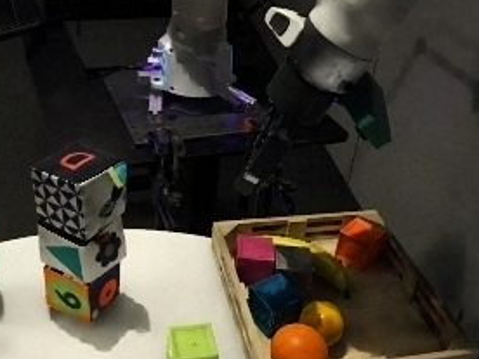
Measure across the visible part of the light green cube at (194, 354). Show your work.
Physical size ≈ 6.6 cm
Edges: (166, 358), (218, 352)
Apparent size = sqrt((218 - 166)^2 + (358 - 352)^2) = 52 px
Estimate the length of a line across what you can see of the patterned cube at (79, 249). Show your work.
Physical size ≈ 10.9 cm
Edges: (40, 251), (126, 247)
Apparent size = sqrt((126 - 40)^2 + (251 - 247)^2) = 86 px
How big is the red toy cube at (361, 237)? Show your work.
Physical size ≈ 7.4 cm
Edges: (349, 265), (369, 223)
Apparent size = sqrt((369 - 349)^2 + (265 - 223)^2) = 47 px
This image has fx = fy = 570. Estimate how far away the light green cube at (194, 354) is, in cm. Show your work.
Distance from the camera = focal length * physical size / apparent size = 570 * 6.6 / 52 = 72.3 cm
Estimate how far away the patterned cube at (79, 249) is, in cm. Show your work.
Distance from the camera = focal length * physical size / apparent size = 570 * 10.9 / 86 = 72.2 cm
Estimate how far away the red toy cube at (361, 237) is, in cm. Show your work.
Distance from the camera = focal length * physical size / apparent size = 570 * 7.4 / 47 = 89.7 cm
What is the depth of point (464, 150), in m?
1.628
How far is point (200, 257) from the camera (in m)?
0.902
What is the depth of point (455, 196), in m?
1.671
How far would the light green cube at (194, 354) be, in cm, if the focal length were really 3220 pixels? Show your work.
Distance from the camera = focal length * physical size / apparent size = 3220 * 6.6 / 52 = 408.7 cm
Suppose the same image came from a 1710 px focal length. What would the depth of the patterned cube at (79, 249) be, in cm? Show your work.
Distance from the camera = focal length * physical size / apparent size = 1710 * 10.9 / 86 = 216.7 cm
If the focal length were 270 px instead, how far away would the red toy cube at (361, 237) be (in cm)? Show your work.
Distance from the camera = focal length * physical size / apparent size = 270 * 7.4 / 47 = 42.5 cm
